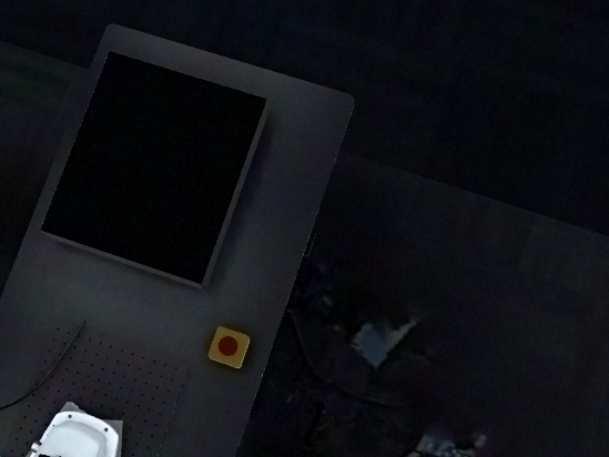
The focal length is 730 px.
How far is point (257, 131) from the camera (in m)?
1.569
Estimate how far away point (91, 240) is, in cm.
152.4
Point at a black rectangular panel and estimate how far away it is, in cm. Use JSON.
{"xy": [130, 183], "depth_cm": 153.7}
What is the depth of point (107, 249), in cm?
151.9
